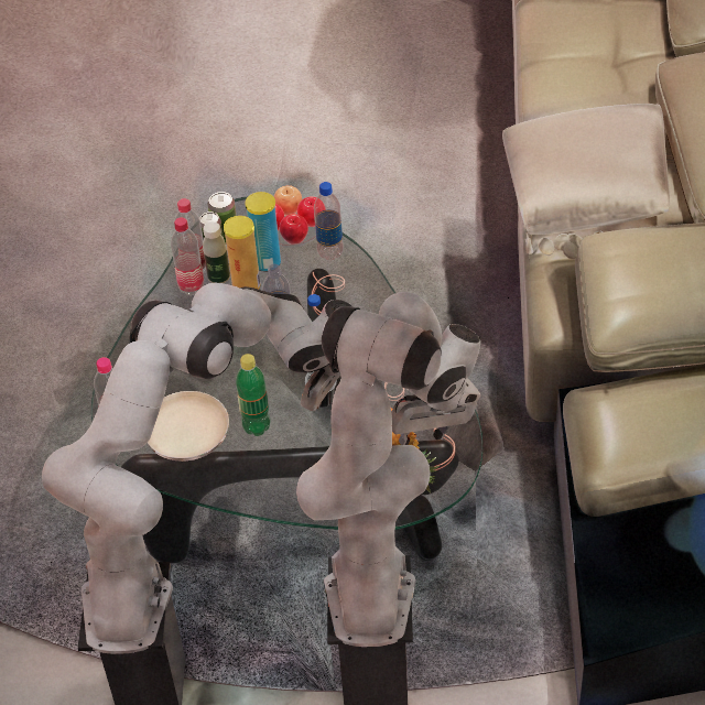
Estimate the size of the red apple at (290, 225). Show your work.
Real span ≈ 7.2 cm
Endpoints: (283, 218), (304, 239)
Span in the image = √((304 - 283)² + (239 - 218)²) = 30 px
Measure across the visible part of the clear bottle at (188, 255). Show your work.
Real span ≈ 6.2 cm
Endpoints: (173, 258), (199, 254)
Span in the image = √((199 - 173)² + (258 - 254)²) = 26 px
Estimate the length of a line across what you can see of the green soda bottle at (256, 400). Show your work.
Real span ≈ 6.2 cm
Endpoints: (239, 403), (267, 399)
Span in the image = √((267 - 239)² + (403 - 399)²) = 28 px
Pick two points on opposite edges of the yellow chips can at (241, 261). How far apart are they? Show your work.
Real span ≈ 6.7 cm
Endpoints: (229, 263), (257, 259)
Span in the image = √((257 - 229)² + (263 - 259)²) = 28 px
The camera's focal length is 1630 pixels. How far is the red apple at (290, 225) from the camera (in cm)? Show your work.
Distance = focal length · real span / span in the image = 1630 · 7.2 / 30 = 391.2 cm
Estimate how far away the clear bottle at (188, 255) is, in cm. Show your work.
Distance = focal length · real span / span in the image = 1630 · 6.2 / 26 = 388.7 cm
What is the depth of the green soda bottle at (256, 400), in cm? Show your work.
Distance = focal length · real span / span in the image = 1630 · 6.2 / 28 = 360.9 cm
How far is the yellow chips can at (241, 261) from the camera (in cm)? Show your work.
Distance = focal length · real span / span in the image = 1630 · 6.7 / 28 = 390.0 cm
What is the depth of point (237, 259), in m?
3.831
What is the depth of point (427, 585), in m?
3.785
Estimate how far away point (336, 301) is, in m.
3.444
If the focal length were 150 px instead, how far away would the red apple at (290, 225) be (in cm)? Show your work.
Distance = focal length · real span / span in the image = 150 · 7.2 / 30 = 36.0 cm
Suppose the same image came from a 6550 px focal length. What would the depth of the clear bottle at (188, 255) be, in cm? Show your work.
Distance = focal length · real span / span in the image = 6550 · 6.2 / 26 = 1561.9 cm
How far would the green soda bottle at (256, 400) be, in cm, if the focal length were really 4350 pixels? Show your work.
Distance = focal length · real span / span in the image = 4350 · 6.2 / 28 = 963.2 cm
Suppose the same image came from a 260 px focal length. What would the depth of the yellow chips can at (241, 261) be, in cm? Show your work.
Distance = focal length · real span / span in the image = 260 · 6.7 / 28 = 62.2 cm
